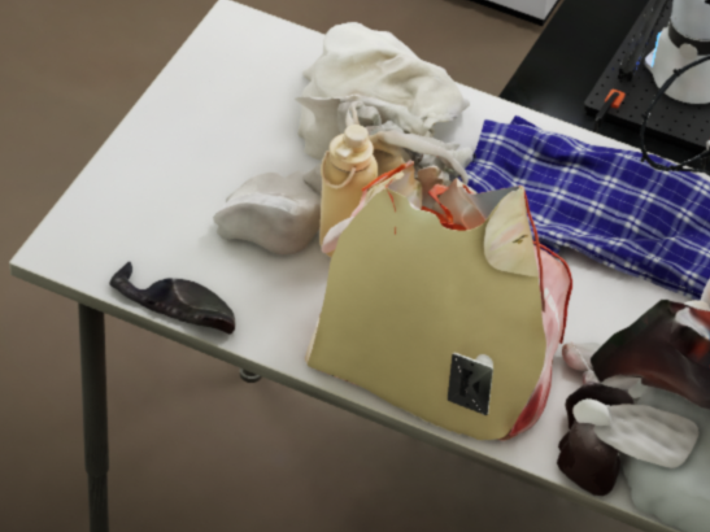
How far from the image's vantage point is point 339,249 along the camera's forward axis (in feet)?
14.567

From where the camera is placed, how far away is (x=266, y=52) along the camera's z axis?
512.5cm

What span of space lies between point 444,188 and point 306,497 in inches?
43.98

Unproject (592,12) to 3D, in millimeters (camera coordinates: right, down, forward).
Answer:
(446, -477, 5316)

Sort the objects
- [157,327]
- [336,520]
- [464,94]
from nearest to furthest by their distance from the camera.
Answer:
[157,327] < [464,94] < [336,520]

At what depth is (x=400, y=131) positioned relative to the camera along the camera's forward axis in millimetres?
4814

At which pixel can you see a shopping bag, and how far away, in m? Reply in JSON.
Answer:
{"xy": [454, 292], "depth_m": 4.389}

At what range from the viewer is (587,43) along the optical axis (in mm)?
5255

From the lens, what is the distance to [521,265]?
439.0 centimetres

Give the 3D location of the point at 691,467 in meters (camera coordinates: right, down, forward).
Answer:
(0.519, 0.312, 4.377)

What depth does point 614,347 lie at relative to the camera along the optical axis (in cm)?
442.2

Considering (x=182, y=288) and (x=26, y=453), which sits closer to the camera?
(x=182, y=288)

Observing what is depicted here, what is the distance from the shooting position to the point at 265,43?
5.142 metres

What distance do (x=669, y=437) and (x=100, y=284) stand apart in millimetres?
995

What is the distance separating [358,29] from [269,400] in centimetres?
105.3

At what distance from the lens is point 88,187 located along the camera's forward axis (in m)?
4.874

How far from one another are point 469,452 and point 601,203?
579mm

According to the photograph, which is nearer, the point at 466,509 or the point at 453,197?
the point at 453,197
